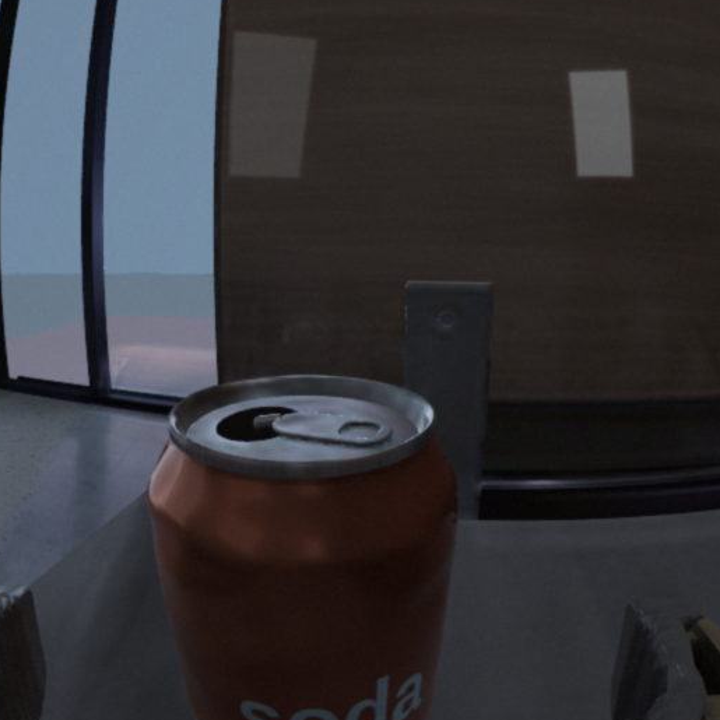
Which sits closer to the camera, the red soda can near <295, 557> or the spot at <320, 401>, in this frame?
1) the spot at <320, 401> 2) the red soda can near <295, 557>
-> 2
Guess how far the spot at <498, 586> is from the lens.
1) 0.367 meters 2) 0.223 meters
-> 2
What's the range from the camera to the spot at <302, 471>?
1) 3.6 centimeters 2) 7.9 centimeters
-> 2
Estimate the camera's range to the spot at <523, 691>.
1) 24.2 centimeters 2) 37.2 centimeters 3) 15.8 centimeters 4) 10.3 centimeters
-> 3
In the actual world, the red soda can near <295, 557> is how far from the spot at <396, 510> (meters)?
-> 0.018 meters
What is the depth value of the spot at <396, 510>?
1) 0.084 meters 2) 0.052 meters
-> 1
